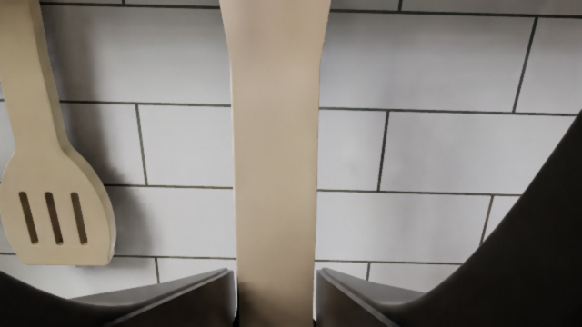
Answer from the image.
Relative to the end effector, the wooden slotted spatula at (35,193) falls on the left.
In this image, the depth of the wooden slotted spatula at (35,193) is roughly 7.2 inches.
